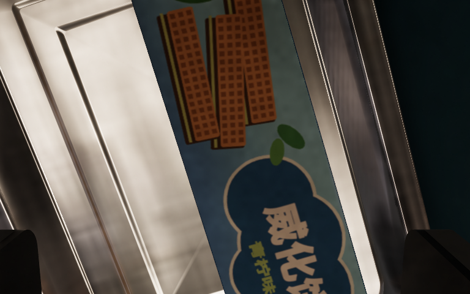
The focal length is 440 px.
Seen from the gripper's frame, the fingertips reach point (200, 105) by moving 1.0 centimeters left, 2.4 centimeters up and 8.2 centimeters forward.
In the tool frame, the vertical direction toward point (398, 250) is down.
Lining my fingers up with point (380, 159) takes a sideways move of 6.7 centimeters right.
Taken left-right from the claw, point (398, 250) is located 7.9 centimeters right.
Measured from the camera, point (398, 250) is 20.9 centimeters away.
